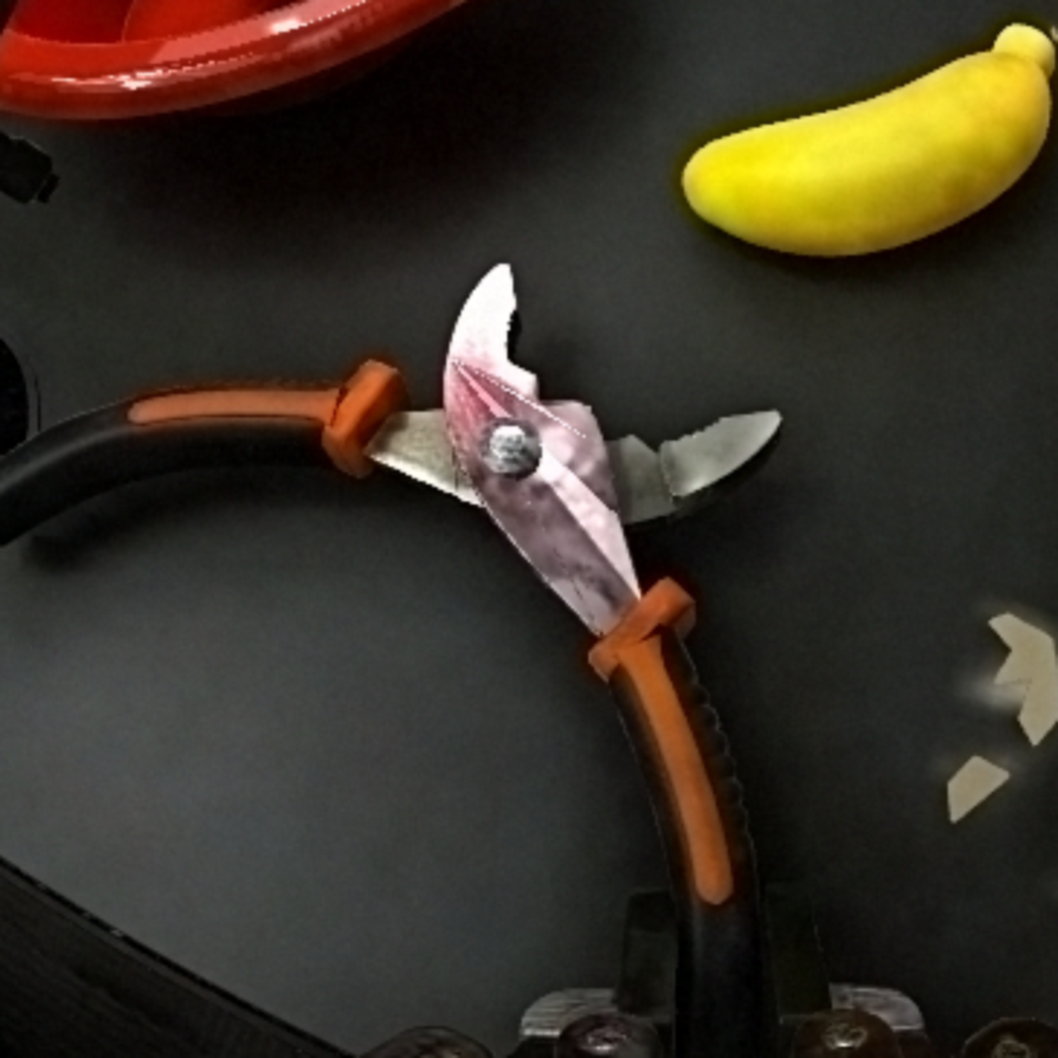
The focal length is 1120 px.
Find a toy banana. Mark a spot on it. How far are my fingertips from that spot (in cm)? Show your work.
Where the fingertips would meet: at (712, 930), depth ≈ 15.9 cm
Toy banana: at (871, 157), depth ≈ 20.4 cm
Forward = object depth - fingertip depth = 20.4 - 15.9 = 4.5 cm
Right of the fingertips ≈ 3.1 cm
Down from the fingertips ≈ -12.8 cm
Total distance = sqrt(forward^2 + right^2 + down^2) = sqrt(4.5^2 + 3.1^2 + (-12.8)^2) = 13.9 cm
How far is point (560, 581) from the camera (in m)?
0.173
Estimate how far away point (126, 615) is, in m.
0.191
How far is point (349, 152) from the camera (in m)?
0.243
